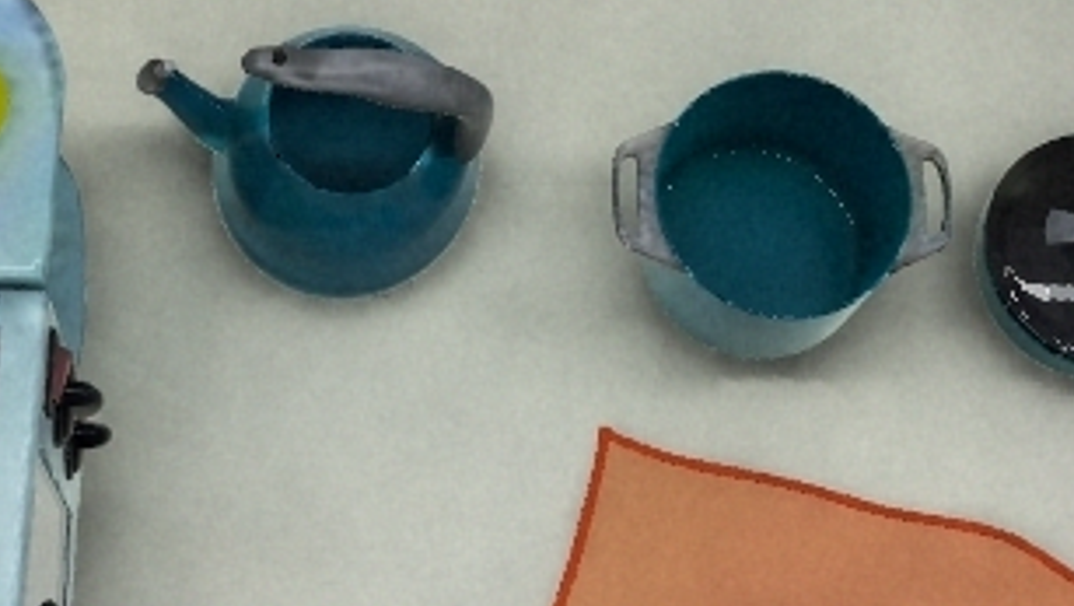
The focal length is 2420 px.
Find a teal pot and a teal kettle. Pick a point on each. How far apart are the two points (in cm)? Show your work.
Teal pot: pixel (785, 260), depth ≈ 111.8 cm
Teal kettle: pixel (400, 152), depth ≈ 111.6 cm
Difference across the image ≈ 18.5 cm
Depth difference = 111.8 - 111.6 = 0.2 cm
Straight-line distance = √(difference across the image² + depth difference²) = √(18.5² + 0.2²) = 18.5 cm
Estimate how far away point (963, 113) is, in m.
1.150
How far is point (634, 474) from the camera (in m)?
1.083
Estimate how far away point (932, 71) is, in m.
1.155
